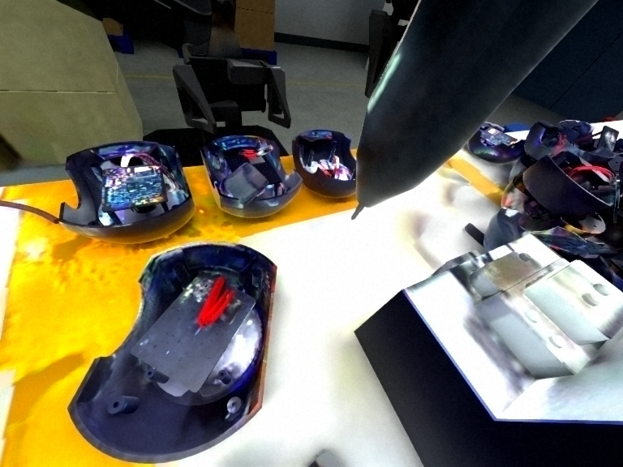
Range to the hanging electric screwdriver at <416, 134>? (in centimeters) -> The camera sees the hanging electric screwdriver at <416, 134> at a depth of 6 cm.
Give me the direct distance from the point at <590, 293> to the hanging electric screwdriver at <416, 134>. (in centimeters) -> The hanging electric screwdriver at <416, 134> lies at a distance from the point at <590, 293> of about 10 cm.
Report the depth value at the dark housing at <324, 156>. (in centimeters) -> The distance between the lens and the dark housing at <324, 156> is 30 cm.
